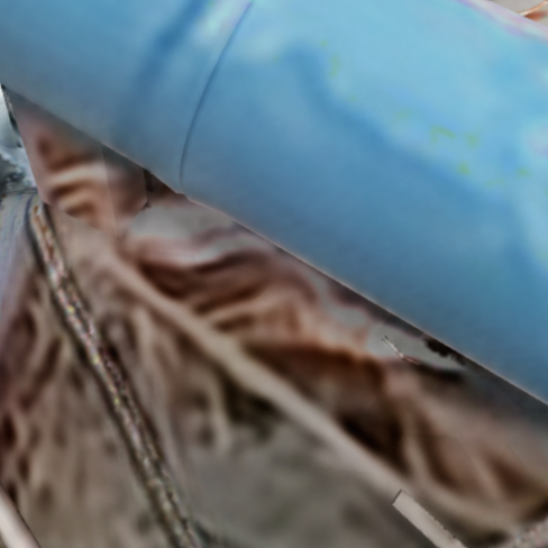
larger camera distance the point at (428, 518) or the point at (311, 160) - the point at (428, 518)
the point at (421, 15) depth - 144 millimeters
farther of the point at (393, 430) and the point at (383, 30) - the point at (393, 430)
the point at (349, 0)/the point at (290, 262) farther from lens - the point at (290, 262)
dist the point at (311, 160) to the point at (428, 518) - 104 millimeters
